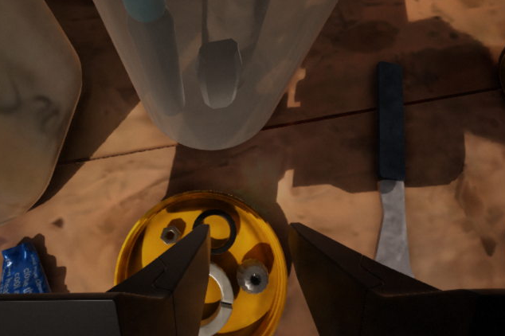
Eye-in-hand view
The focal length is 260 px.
Are my fingertips within 3 inches of the small black ring seen at (232, 233)?
A: Yes B: No

A

Are my fingertips within 3 inches of the skewer end nut seen at (249, 275)?
A: No B: Yes

B

Are my fingertips within 1 inch of the silver notched ring seen at (226, 288)?
A: Yes B: No

B

